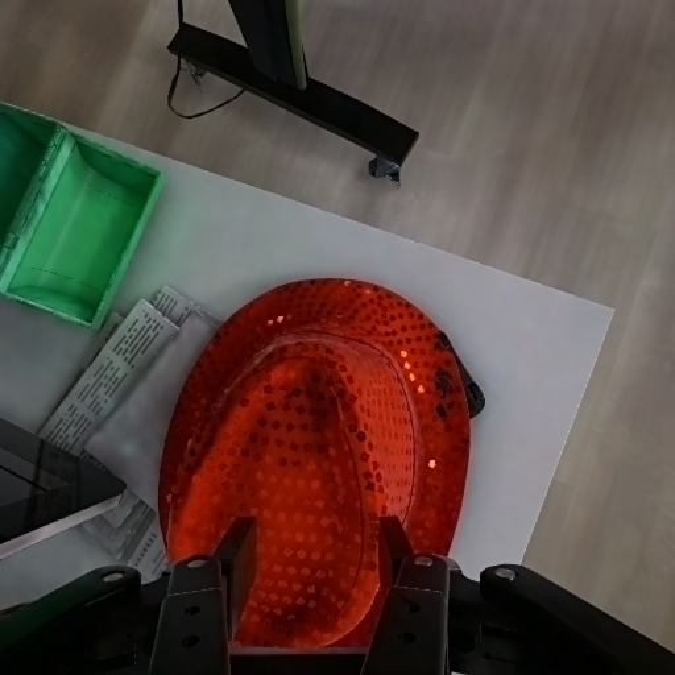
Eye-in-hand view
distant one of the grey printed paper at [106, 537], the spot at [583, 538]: the spot at [583, 538]
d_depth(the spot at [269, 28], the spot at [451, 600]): 637 mm
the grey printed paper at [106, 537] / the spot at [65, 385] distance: 132 mm
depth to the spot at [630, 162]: 895 mm
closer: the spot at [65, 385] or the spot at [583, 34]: the spot at [65, 385]
